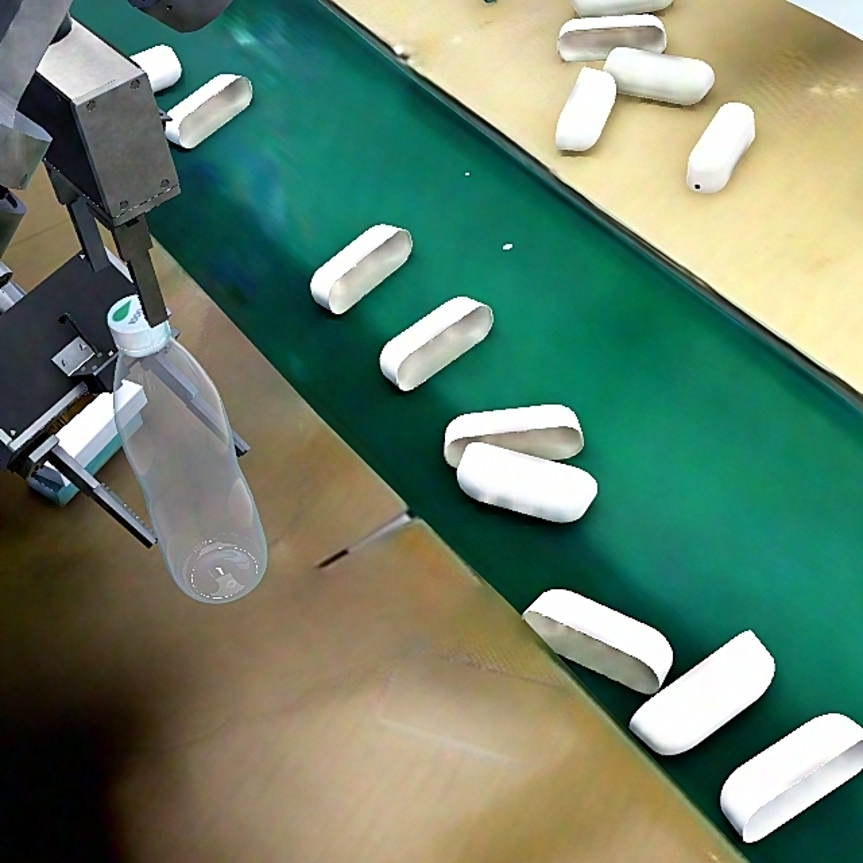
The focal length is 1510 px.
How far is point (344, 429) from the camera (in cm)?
126.2
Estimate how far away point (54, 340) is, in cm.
105.3
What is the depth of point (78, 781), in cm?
102.9
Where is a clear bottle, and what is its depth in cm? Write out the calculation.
Location: (213, 541)
Edges: (141, 487), (235, 456)
Span in pixels = √((235 - 141)² + (487 - 456)²) = 99 px
True span ≈ 6.7 cm
Depth = focal length × true span / span in pixels = 1510 × 6.7 / 99 = 102.2 cm
